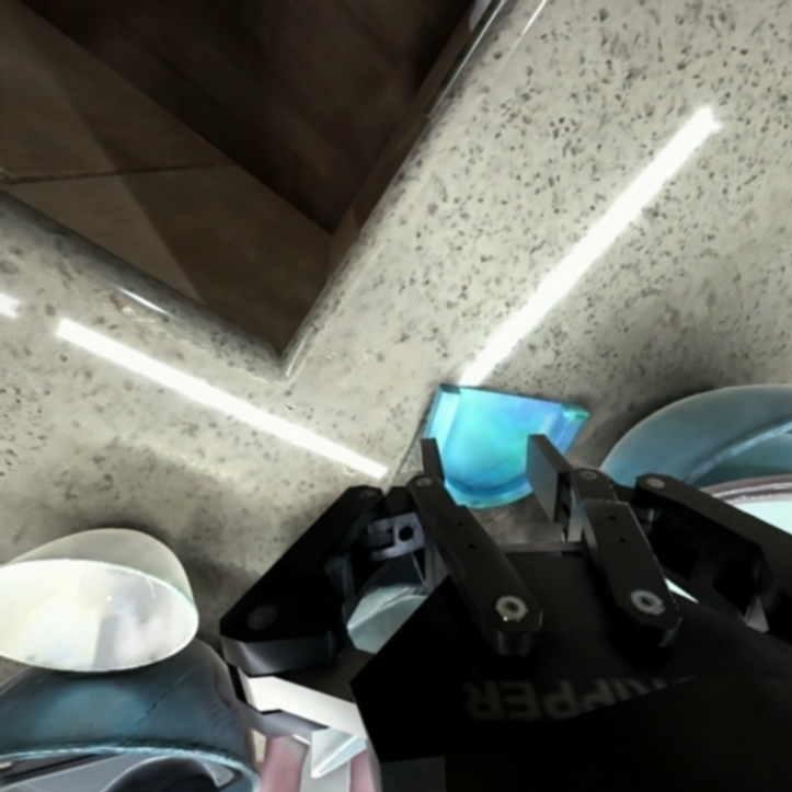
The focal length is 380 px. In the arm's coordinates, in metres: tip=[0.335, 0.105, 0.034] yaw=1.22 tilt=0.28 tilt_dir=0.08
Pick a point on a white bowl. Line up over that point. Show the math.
White bowl: at (119, 595)
Spot straight below the gripper: (438, 361)
Offset right in the image ≈ -0.260 m
Offset up in the image ≈ -0.170 m
Image right, in the arm's axes = (cos(yaw), sin(yaw)) = (cos(1.22), sin(1.22)) = (0.344, 0.939)
Image up, in the arm's axes = (-sin(yaw), cos(yaw)) = (-0.939, 0.344)
Move = offset right · image right + offset up · image up = -0.260 · (0.344, 0.939) + (-0.170) · (-0.939, 0.344) = (0.070, -0.303) m
New position = tip + move = (0.335, 0.105) + (0.070, -0.303) = (0.405, -0.198) m
Distance to move = √(0.070² + (-0.303)²) = 0.311 m
Lined up before the move (within 0.02 m)? 0.311 ≥ 0.02, so no
